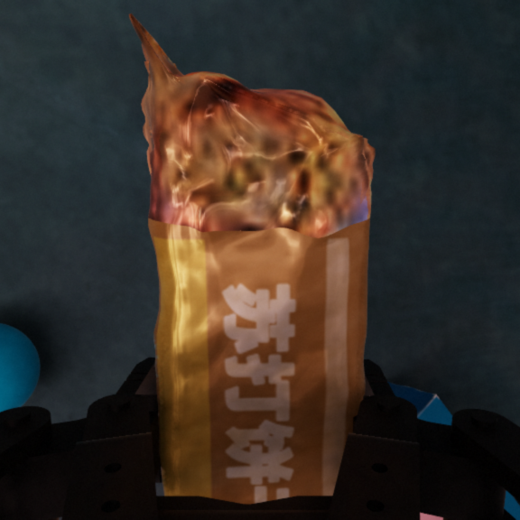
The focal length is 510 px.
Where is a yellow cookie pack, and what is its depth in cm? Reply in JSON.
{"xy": [250, 158], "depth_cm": 10.0}
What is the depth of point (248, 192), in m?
0.101
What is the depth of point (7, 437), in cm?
9.4
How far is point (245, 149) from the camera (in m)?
0.099
